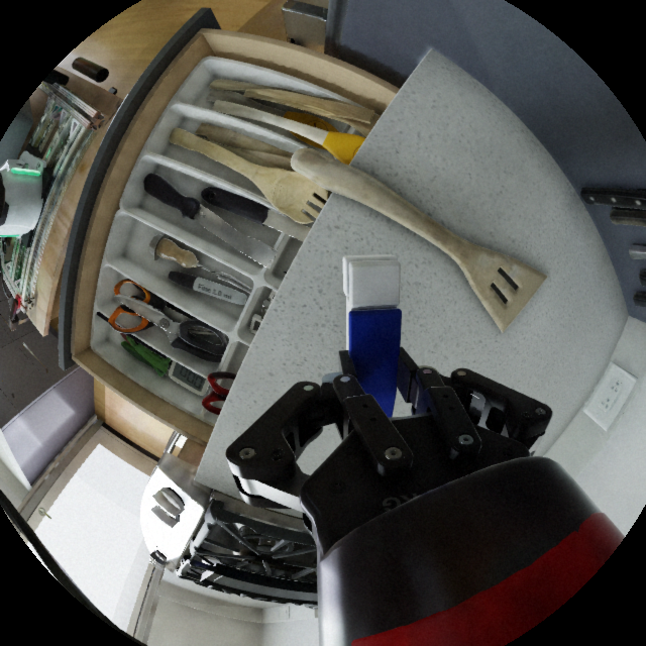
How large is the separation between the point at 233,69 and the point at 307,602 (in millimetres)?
1317

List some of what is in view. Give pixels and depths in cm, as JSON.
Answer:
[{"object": "open drawer", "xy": [114, 155], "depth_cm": 22.3}, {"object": "light wooden spatula", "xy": [479, 276], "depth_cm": 21.9}]

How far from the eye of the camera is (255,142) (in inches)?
11.35

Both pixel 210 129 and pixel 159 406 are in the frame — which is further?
pixel 159 406

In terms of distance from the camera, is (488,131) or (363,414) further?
(488,131)

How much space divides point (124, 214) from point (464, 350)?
20.83 inches

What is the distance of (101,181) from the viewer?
23.1 centimetres

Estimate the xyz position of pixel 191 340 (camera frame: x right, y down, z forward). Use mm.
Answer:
(-213, 29, 375)

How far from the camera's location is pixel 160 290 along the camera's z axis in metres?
0.34

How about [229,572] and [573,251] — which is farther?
[229,572]

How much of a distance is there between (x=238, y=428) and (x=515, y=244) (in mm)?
389

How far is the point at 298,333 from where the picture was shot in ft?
0.80

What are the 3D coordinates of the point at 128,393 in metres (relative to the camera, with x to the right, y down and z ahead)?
(-0.348, 0.126, 0.352)

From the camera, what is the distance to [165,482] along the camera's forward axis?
315mm

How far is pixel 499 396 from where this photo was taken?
95mm

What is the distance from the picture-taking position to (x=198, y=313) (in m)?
0.35

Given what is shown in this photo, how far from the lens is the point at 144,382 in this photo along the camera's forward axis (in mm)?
390

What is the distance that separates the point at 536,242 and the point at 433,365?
7.85 inches
